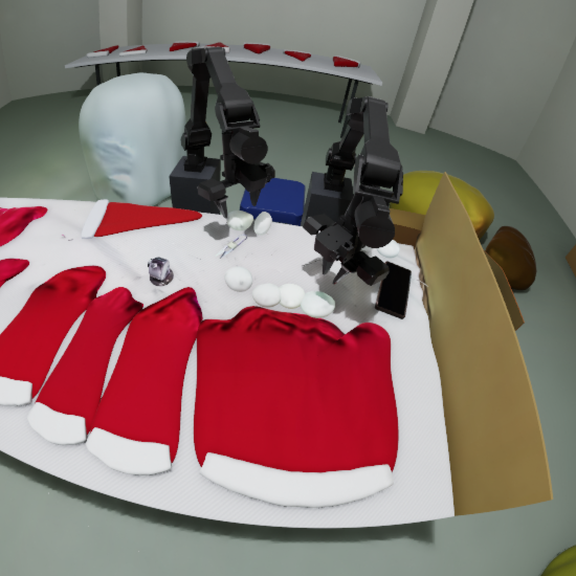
If I'm looking through this camera, how far away is the white cotton ball near (x=236, y=279)? [cm] Format: JSON
=> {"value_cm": 66.5}
Which object, the brown cardboard panel near (x=460, y=307) or the point at (x=208, y=414), has more distance to the camera? Format: JSON
=> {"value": "brown cardboard panel near (x=460, y=307)"}
what depth is the point at (x=279, y=514) at
[cm] Format: JSON
=> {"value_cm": 42.8}
What's the length of the vector from the brown cardboard panel near (x=460, y=307) to the point at (x=208, y=414)? [cm] Format: JSON
=> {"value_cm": 52.9}
please estimate depth for the point at (x=332, y=410)
[cm] Format: JSON
=> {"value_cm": 52.0}
In this picture, how far from the camera is the point at (x=310, y=307)? [cm] Format: JSON
=> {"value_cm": 65.7}
i need the depth for the point at (x=507, y=238)
[cm] Format: JSON
=> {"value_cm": 184.8}
